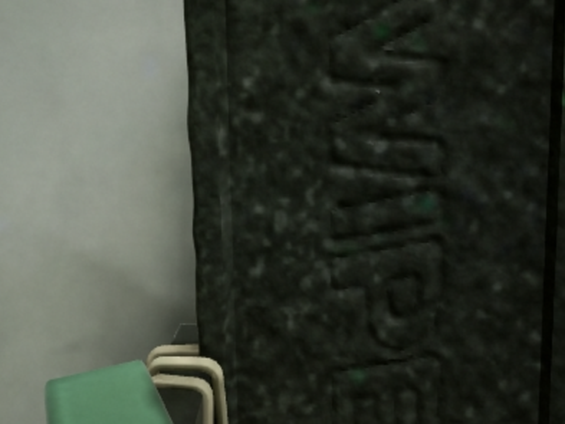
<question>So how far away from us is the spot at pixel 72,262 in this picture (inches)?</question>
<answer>6.0 in.</answer>
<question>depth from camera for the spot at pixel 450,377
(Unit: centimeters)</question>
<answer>Maybe 9.7 cm.</answer>
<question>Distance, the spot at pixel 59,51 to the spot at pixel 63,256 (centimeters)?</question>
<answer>4.0 cm</answer>
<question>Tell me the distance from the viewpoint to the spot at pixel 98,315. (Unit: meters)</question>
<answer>Roughly 0.154 m from the viewpoint.</answer>
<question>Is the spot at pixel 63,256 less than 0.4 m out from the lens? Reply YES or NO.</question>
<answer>YES</answer>
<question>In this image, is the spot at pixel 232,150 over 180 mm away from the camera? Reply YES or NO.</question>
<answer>NO</answer>
